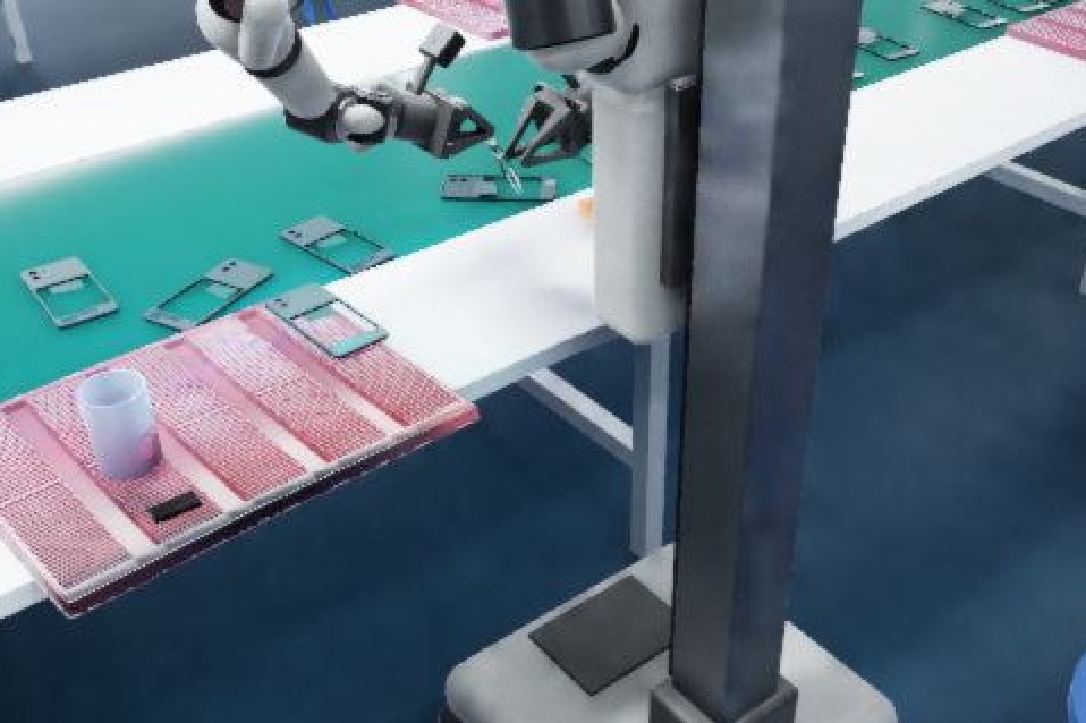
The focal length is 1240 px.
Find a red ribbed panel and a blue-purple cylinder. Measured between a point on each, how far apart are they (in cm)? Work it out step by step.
Red ribbed panel: pixel (359, 411), depth ≈ 132.4 cm
Blue-purple cylinder: pixel (125, 424), depth ≈ 117.8 cm
Difference in the image plane ≈ 19.4 cm
Depth difference = 132.4 - 117.8 = 14.6 cm
Total distance = √(difference in the image plane² + depth difference²) = √(19.4² + 14.6²) = 24.3 cm
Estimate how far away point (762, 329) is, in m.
1.22
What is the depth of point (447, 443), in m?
2.52
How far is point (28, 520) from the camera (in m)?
1.17
